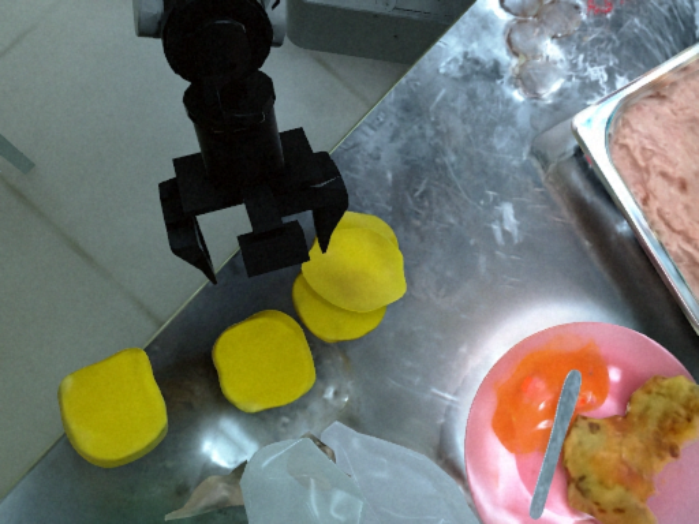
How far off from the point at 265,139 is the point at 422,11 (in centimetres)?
92.2

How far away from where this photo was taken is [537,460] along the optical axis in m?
0.702

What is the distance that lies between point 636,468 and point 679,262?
185 mm

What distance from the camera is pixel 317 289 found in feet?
2.294

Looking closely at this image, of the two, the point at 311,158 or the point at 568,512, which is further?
the point at 568,512

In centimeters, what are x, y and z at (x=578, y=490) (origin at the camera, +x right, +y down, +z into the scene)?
(19.8, 19.8, 68.9)

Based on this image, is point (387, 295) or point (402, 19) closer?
point (387, 295)

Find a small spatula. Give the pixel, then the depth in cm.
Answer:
(550, 461), 69.1 cm

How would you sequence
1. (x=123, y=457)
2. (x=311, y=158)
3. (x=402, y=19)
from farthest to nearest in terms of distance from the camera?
(x=402, y=19) → (x=123, y=457) → (x=311, y=158)

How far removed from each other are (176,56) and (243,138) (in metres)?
0.076

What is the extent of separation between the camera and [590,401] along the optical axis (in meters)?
0.712

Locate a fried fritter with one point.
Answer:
[630,457]

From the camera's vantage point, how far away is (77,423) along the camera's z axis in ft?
2.096

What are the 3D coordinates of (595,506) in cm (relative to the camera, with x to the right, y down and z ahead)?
(21.2, 21.1, 68.3)

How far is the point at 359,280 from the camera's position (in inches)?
27.72

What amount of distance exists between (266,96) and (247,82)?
0.023 meters

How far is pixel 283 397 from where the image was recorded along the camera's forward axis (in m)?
0.672

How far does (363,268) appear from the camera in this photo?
2.317ft

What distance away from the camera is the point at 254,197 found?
1.761 ft
